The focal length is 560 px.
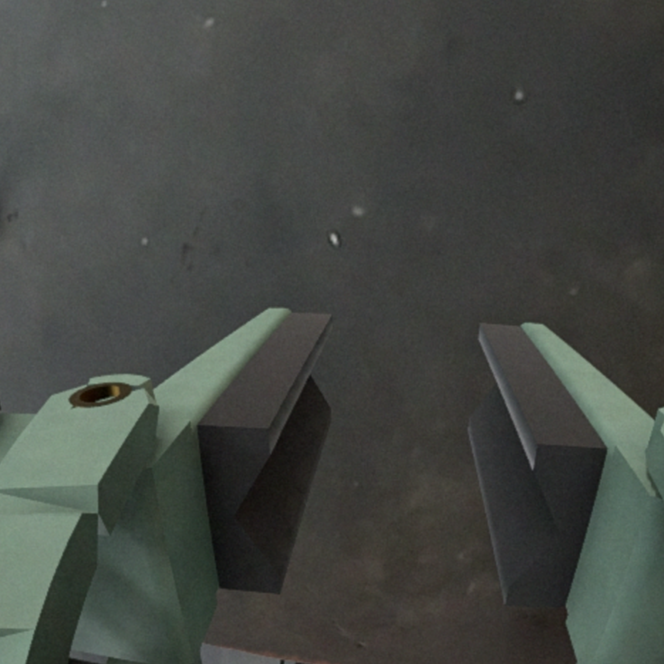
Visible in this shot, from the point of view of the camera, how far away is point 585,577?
0.167ft

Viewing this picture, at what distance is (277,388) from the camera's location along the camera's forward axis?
65 millimetres

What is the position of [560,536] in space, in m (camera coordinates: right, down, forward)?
(0.024, 0.021, 0.053)

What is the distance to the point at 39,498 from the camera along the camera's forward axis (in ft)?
0.106

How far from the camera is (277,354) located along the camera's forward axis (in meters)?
0.078

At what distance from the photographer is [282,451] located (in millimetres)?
77

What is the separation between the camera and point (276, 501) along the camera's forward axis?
0.068 m

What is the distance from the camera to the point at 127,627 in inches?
1.92

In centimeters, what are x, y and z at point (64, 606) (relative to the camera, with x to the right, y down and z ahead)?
(-1.4, 1.3, 2.5)

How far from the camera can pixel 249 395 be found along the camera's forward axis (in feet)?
0.206

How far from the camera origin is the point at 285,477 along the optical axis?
74mm

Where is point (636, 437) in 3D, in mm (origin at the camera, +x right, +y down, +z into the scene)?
(31, 10, 51)
